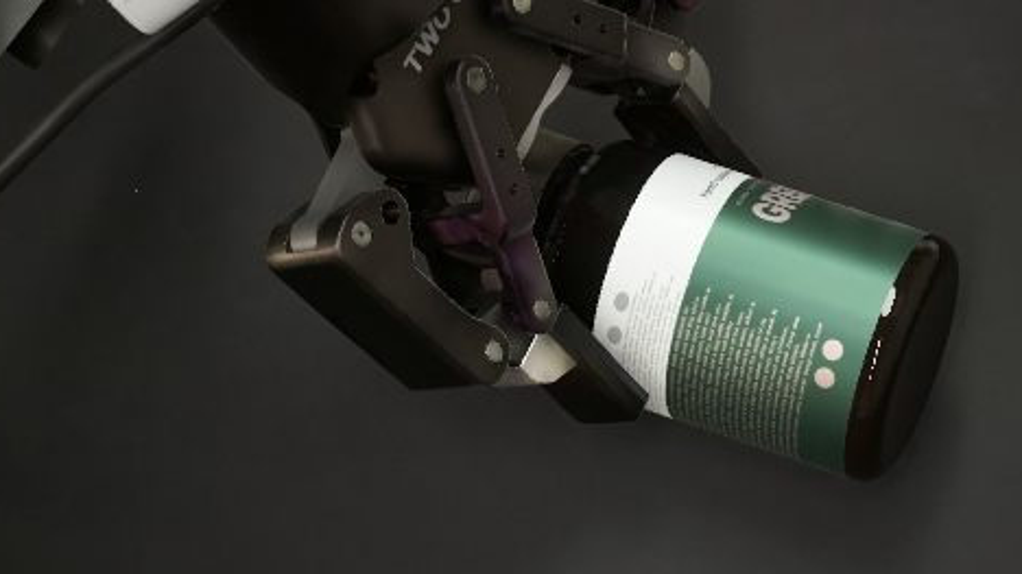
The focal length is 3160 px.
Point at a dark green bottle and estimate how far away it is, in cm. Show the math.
Location: (658, 238)
Edges: (692, 425), (773, 183)
Apparent size = √((773 − 692)² + (425 − 183)²) = 255 px
Real size ≈ 6.3 cm
Distance = focal length × real size ÷ apparent size = 3160 × 6.3 ÷ 255 = 78.1 cm
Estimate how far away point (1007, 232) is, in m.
0.843
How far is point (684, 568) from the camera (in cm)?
79.6
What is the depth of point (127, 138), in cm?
87.8
